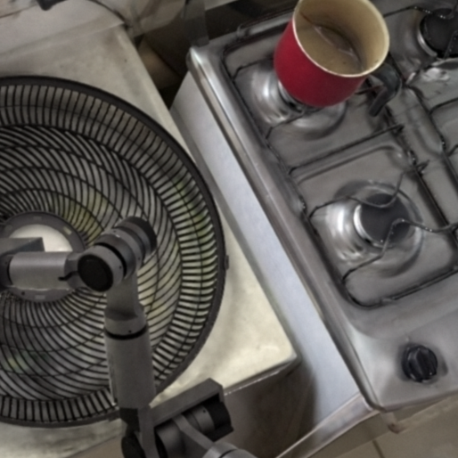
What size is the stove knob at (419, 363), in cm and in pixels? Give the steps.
Real size ≈ 5.3 cm
Opposite edges: (419, 344), (419, 383)
Size in pixels = 383 − 344 = 39 px
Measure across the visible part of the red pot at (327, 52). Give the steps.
Real size ≈ 17.1 cm
Opposite edges: (287, 26), (401, 83)
Size in pixels = √((401 − 287)² + (83 − 26)²) = 127 px
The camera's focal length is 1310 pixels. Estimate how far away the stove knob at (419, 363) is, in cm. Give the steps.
Depth = focal length × real size ÷ size in pixels = 1310 × 5.3 ÷ 39 = 178.0 cm
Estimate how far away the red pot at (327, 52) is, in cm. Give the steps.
Depth = focal length × real size ÷ size in pixels = 1310 × 17.1 ÷ 127 = 176.4 cm
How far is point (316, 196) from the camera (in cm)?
181.3
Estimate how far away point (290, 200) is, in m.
1.802
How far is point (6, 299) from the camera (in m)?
1.751
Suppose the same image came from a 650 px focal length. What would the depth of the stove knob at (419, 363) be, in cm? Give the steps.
Depth = focal length × real size ÷ size in pixels = 650 × 5.3 ÷ 39 = 88.3 cm
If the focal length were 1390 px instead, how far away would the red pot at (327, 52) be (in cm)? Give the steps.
Depth = focal length × real size ÷ size in pixels = 1390 × 17.1 ÷ 127 = 187.2 cm
